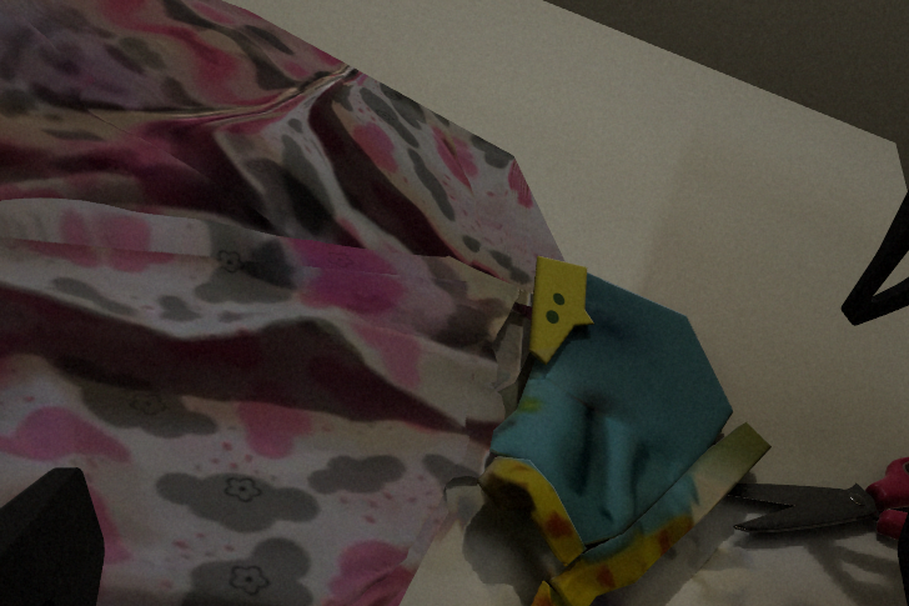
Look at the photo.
- fingertips to the spot at (781, 594) under 23 inches?
= Yes
